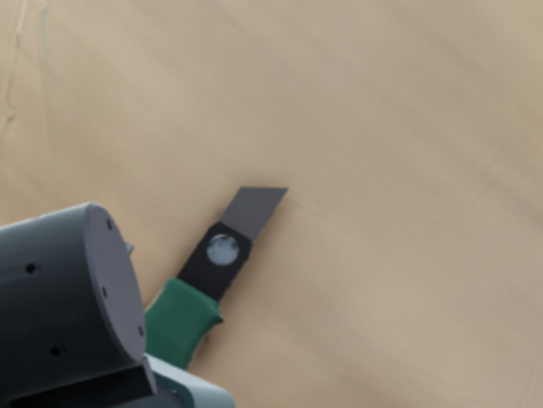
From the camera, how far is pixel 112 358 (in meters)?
1.109

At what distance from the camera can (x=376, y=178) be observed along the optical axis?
1519 millimetres

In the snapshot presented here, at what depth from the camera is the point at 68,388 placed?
3.710ft

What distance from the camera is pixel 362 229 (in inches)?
59.56

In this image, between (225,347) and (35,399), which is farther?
(225,347)

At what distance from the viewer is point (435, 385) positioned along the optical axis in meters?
1.488

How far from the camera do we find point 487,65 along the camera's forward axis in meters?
1.530

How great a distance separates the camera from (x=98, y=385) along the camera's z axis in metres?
1.130

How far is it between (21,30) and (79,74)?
0.034m

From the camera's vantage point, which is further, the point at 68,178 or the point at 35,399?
the point at 68,178

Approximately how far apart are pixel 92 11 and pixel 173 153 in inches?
3.00

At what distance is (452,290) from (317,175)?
0.256 feet

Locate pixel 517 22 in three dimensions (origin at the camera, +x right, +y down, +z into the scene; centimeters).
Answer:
(10.6, -7.8, 153.4)

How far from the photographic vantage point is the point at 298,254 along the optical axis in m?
1.512

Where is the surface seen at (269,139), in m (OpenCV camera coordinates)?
(-0.001, -0.028, 1.530)

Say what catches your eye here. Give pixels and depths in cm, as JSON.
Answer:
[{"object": "green utility knife", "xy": [183, 328], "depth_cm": 149.0}]

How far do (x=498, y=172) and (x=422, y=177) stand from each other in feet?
0.106
